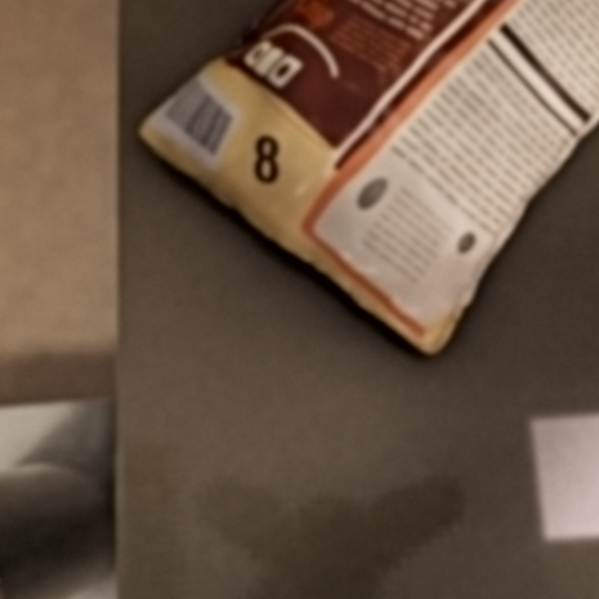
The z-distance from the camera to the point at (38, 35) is 1326mm.
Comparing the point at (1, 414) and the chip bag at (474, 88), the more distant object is the point at (1, 414).
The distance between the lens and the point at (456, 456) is 287mm.
